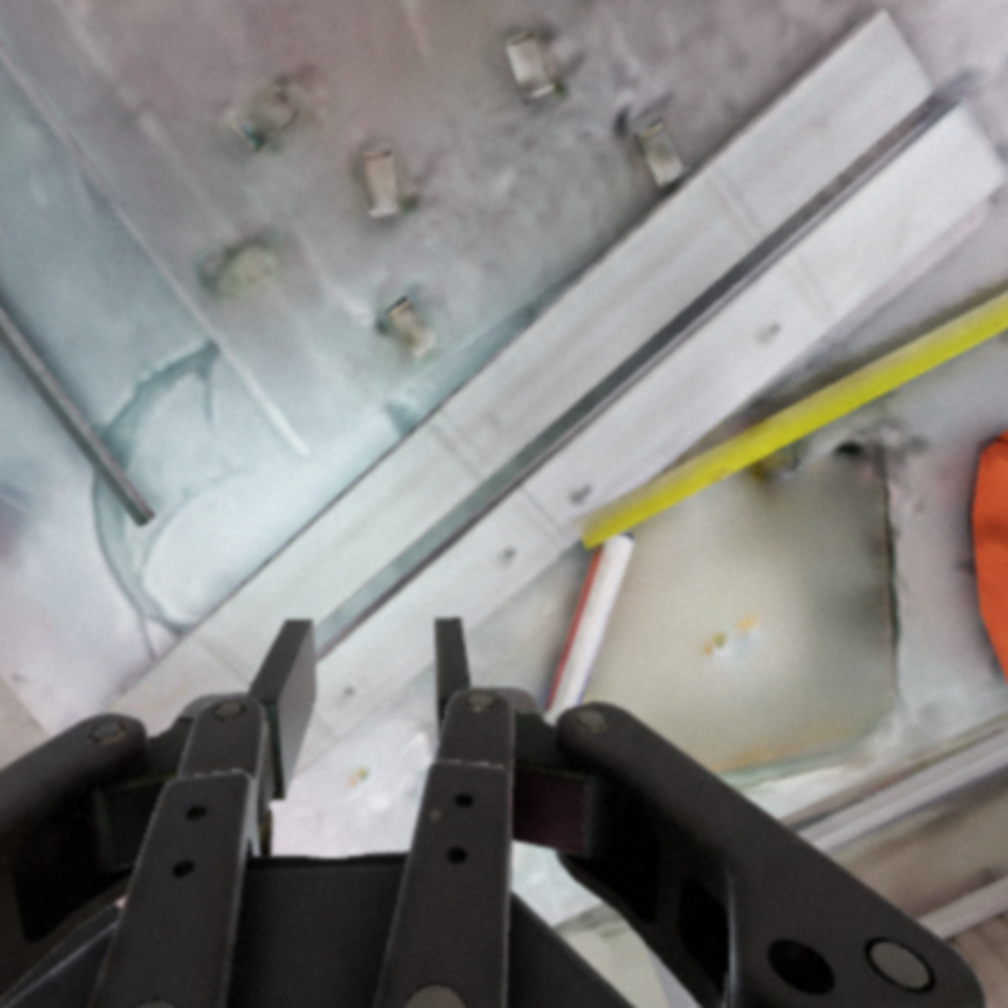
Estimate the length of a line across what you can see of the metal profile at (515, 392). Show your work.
True size ≈ 2.6 cm
Opposite edges: (488, 360), (546, 427)
Size in the image = sqrt((546 - 488)^2 + (427 - 360)^2) = 89 px
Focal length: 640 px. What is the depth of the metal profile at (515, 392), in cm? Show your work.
Depth = focal length * true size / size in the image = 640 * 2.6 / 89 = 18.7 cm
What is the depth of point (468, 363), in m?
0.19
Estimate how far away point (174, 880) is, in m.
0.07
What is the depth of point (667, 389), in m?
0.19
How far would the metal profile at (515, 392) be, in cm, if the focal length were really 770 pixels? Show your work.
Depth = focal length * true size / size in the image = 770 * 2.6 / 89 = 22.5 cm
